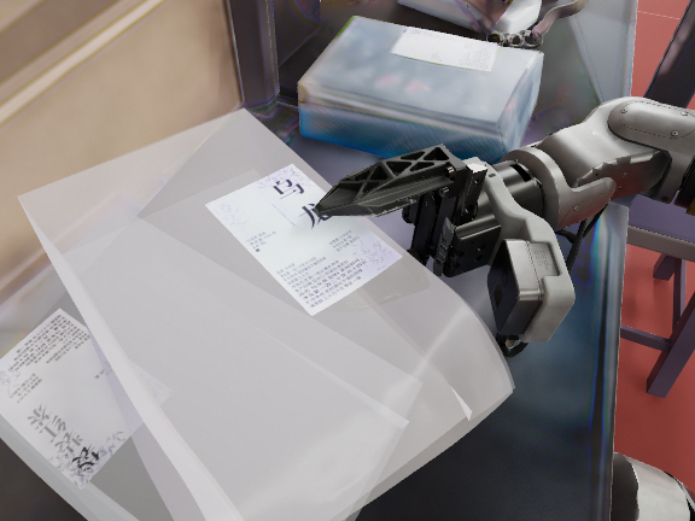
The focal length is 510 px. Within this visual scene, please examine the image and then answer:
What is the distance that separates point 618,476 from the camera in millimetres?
394

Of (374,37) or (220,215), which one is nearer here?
(220,215)

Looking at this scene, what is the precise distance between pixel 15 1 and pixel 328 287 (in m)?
0.241

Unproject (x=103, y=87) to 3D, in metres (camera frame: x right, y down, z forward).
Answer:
(-0.180, -0.128, 0.371)

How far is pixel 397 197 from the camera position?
26.2cm

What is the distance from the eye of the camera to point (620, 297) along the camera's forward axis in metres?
0.406

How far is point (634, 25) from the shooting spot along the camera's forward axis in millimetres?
704

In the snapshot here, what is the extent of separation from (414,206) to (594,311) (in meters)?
0.179

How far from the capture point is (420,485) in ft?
1.014

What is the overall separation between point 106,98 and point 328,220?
0.713ft

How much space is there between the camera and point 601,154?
32.2 centimetres

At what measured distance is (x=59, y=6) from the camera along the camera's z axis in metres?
0.313

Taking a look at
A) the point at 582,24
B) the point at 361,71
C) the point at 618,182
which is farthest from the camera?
the point at 582,24

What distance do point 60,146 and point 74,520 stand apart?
0.240 metres

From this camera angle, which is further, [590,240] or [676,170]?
[590,240]

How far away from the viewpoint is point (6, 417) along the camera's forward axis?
0.261 metres

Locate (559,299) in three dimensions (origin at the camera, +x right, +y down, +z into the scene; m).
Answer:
(0.106, 0.020, 0.256)
